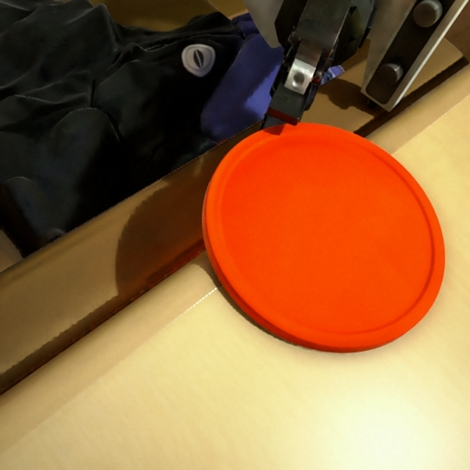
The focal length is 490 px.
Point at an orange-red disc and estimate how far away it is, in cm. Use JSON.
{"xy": [301, 258], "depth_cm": 29.0}
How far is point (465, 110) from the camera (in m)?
0.393
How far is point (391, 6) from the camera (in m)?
0.404
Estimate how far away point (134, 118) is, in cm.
55.1
